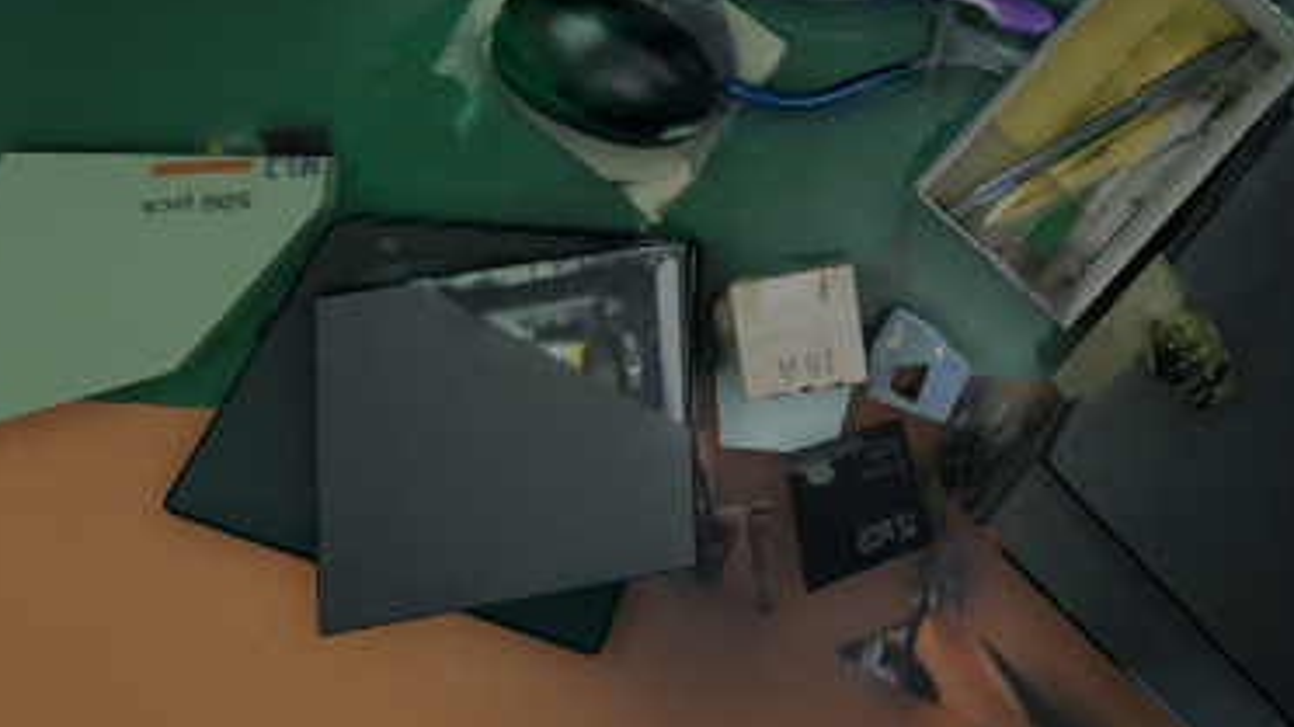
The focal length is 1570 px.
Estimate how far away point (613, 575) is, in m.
0.67
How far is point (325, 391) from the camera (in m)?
0.67
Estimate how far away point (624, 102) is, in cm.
67.0
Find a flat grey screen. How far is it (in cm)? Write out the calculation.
Position in the image: (453, 506)
Endpoints: (316, 464), (695, 405)
Apparent span = √((695 - 316)² + (464 - 405)²) = 384 px
True span ≈ 16.5 cm
Distance from the camera = focal length · true span / apparent span = 1570 · 16.5 / 384 = 67.5 cm
